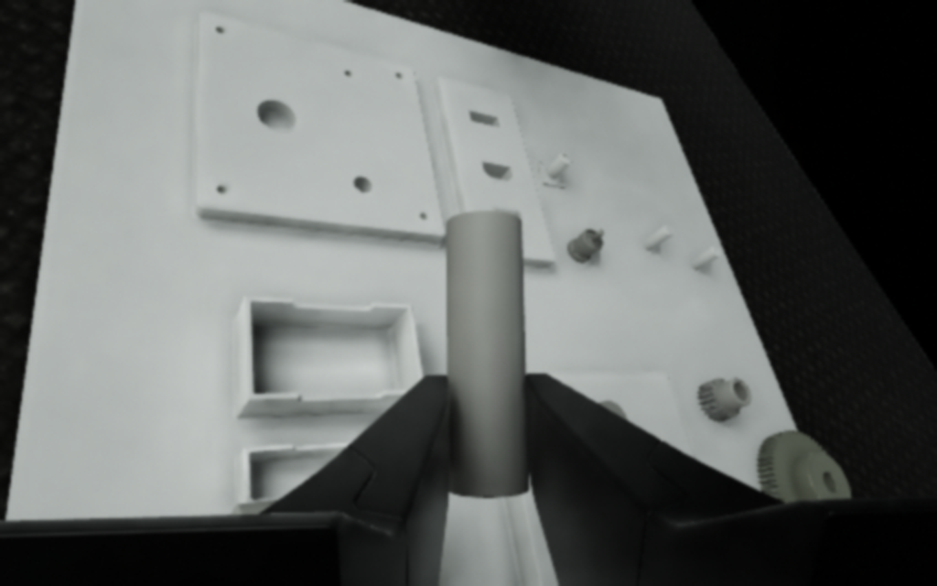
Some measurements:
**Question:** Quick check: width of the small grey gear located at <716, 396>? In m, please.
**Answer:** 0.027

**Question:** closest to cam between the long cylinder located at <495, 462> and the small stepped cylinder located at <584, 240>?
**Answer:** long cylinder

**Question:** Compute the depth of the small grey gear located at <716, 396> in camera coordinates. In m, please.
**Answer:** 0.323

**Question:** Now find how far the small grey gear located at <716, 396> is from the small stepped cylinder located at <584, 240>. In m, please.
**Answer:** 0.111

